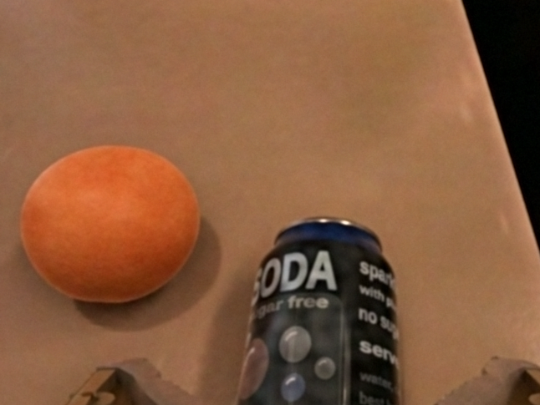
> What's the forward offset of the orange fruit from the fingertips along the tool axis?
approx. 1.1 in
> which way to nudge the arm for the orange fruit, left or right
left
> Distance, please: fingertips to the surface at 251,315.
approx. 1.8 in
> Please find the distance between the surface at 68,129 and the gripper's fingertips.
approx. 10.6 in
